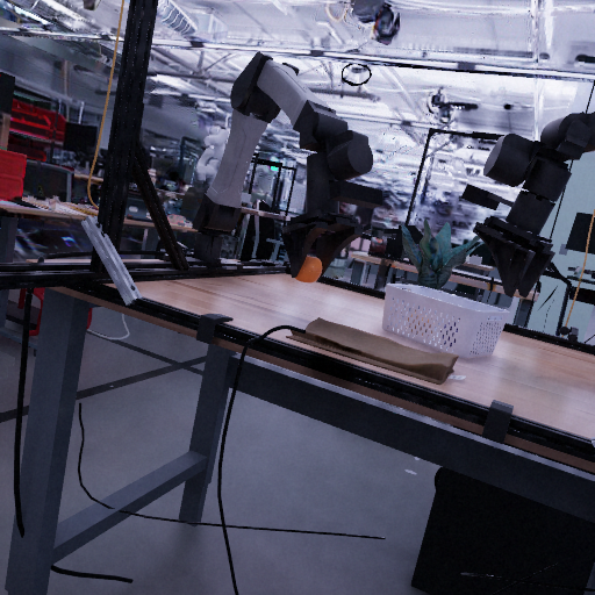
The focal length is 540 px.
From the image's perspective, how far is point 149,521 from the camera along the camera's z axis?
5.449 ft

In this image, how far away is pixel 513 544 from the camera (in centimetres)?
149.6

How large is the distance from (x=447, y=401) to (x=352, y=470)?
1742 mm

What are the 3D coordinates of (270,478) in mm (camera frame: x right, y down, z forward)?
(-106, 699, 2076)

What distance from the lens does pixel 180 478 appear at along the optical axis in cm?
152.2

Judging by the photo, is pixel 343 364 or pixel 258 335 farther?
pixel 258 335

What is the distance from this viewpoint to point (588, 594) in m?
1.232

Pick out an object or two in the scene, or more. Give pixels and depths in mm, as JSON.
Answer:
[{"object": "round orange produce", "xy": [309, 266], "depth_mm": 911}, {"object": "folded olive brown cloth", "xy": [332, 343], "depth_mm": 777}, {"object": "white basket", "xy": [484, 339], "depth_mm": 915}, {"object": "green plant", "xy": [446, 257], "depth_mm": 1234}]

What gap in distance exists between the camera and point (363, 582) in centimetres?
158.5

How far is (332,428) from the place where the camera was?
2.700 m

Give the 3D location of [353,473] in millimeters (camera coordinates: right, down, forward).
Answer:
(237, 741, 2261)

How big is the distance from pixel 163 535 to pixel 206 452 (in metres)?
0.271

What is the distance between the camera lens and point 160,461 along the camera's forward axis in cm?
202.6

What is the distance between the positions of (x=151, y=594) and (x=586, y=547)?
45.12 inches

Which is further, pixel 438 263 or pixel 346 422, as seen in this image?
pixel 346 422

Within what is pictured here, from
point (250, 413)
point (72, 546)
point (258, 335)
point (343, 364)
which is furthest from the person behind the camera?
point (250, 413)

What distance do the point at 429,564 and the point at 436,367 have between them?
112.9 cm

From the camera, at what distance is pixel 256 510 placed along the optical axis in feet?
6.031
